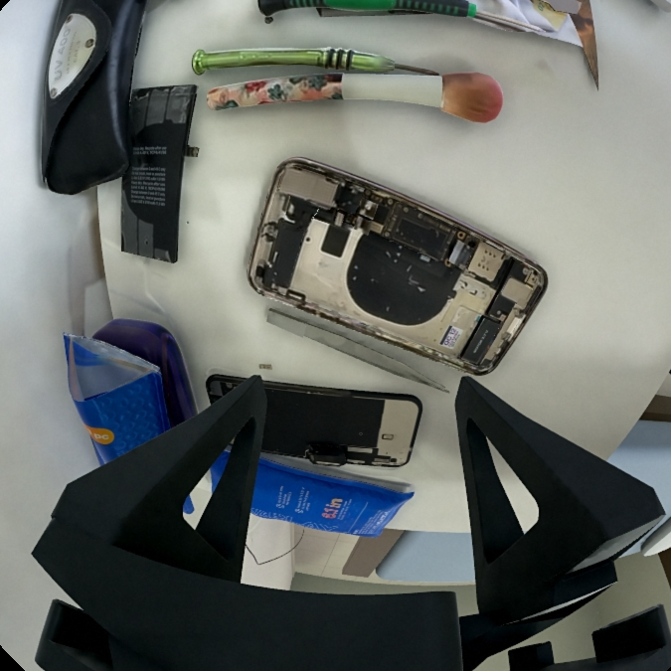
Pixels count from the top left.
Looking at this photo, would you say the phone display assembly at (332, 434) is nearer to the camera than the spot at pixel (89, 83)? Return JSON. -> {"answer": false}
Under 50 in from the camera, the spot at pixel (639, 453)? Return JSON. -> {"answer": true}
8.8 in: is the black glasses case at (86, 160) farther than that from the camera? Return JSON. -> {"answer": false}
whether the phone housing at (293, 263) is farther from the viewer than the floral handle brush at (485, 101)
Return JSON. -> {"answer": true}
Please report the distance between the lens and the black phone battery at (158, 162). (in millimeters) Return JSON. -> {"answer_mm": 138}
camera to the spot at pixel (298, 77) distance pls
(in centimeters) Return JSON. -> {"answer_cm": 10.7}
